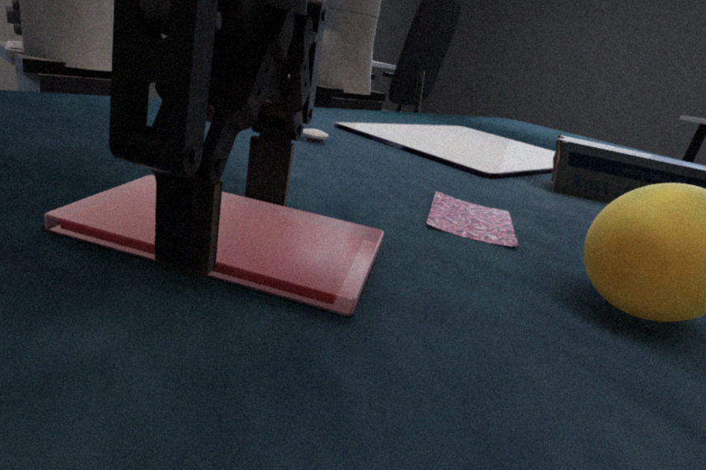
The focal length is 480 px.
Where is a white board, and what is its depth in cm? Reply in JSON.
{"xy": [510, 162], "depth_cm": 53.4}
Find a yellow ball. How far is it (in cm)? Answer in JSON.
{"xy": [644, 240], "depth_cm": 19.8}
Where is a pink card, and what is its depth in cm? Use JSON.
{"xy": [451, 210], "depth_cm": 33.6}
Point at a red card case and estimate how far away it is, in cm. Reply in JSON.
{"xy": [261, 239], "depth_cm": 21.2}
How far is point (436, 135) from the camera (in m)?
0.632
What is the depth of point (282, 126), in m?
0.244
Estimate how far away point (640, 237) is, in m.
0.200
